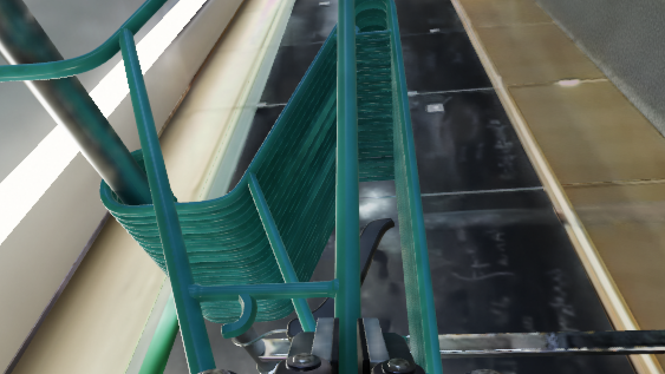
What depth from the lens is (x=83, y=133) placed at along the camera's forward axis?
312 mm

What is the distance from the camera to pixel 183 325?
16.1 centimetres

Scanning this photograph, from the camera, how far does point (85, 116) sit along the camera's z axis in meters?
0.31

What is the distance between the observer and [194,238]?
380 millimetres

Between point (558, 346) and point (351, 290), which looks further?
point (558, 346)

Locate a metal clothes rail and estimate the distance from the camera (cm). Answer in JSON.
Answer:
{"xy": [623, 341], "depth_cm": 62.9}

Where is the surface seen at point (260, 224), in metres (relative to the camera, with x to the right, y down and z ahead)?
(-0.057, 0.030, 0.398)

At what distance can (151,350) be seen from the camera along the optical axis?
1761mm

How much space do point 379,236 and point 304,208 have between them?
0.989 ft

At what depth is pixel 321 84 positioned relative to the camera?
0.44 meters

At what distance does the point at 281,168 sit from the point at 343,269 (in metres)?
0.25

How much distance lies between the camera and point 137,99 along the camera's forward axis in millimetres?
226

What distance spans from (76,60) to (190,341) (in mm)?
164

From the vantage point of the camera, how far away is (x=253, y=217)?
1.251ft

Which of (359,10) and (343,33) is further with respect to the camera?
(359,10)

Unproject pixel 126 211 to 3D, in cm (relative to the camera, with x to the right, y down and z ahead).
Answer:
(-14.4, 1.7, 35.3)

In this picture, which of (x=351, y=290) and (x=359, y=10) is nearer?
(x=351, y=290)

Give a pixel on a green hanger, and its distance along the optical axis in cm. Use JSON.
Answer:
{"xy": [346, 304], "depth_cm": 15.8}
